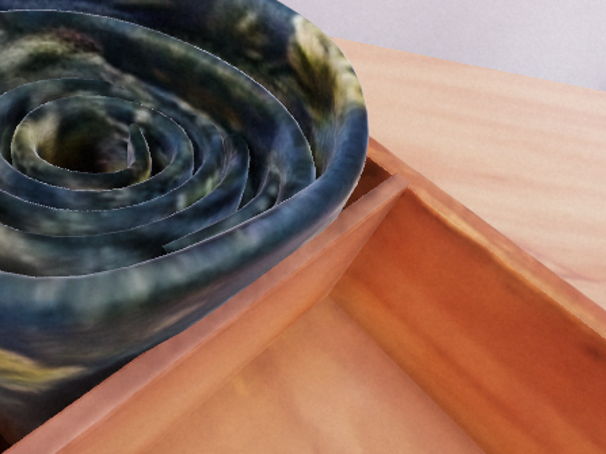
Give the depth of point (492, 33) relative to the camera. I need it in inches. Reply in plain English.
The camera is 10.1in from point (492, 33).
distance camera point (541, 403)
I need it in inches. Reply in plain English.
Close to 3.7in.
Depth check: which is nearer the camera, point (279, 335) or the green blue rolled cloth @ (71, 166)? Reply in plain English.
The green blue rolled cloth @ (71, 166) is in front.
